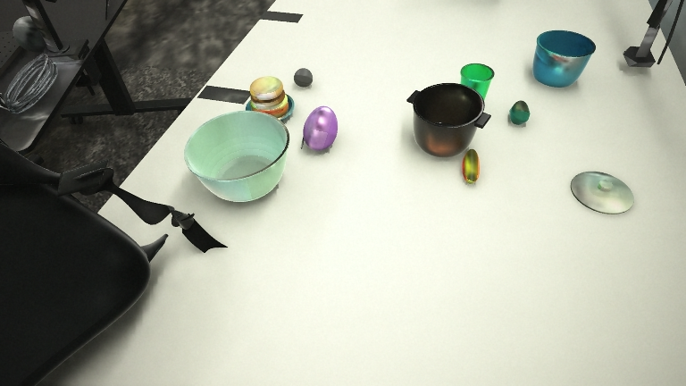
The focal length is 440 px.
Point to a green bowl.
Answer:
[227, 155]

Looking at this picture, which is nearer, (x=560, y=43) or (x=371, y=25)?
(x=560, y=43)

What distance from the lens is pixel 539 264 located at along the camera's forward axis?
60.9 centimetres

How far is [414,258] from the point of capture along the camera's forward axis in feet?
2.036

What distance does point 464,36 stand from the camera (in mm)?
1051

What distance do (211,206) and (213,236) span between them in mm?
61

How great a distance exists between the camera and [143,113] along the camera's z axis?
2209mm

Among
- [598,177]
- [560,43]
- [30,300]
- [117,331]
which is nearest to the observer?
[30,300]

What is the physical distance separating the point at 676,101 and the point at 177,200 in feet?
3.088

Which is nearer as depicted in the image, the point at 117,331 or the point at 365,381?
the point at 365,381

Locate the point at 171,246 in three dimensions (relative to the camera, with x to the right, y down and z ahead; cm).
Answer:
(-25.2, 7.8, 64.8)

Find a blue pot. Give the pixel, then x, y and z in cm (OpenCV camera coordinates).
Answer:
(562,46), at (45.8, -30.5, 92.1)

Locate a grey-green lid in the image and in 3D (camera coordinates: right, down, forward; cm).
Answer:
(604, 196), at (40.2, 0.5, 67.8)

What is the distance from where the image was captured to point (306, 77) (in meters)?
0.899

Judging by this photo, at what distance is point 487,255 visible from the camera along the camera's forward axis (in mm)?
621

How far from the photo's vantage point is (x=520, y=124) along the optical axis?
81.5cm

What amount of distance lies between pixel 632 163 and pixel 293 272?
59.1 cm

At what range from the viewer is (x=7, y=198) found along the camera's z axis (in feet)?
1.566

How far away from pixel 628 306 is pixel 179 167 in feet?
2.303

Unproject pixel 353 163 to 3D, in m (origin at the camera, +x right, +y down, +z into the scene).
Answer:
(0.018, -0.050, 0.758)

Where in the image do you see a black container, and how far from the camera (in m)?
(463,113), 0.795 m

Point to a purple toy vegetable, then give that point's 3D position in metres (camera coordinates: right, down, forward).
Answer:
(317, 129), at (-0.043, -0.108, 0.744)
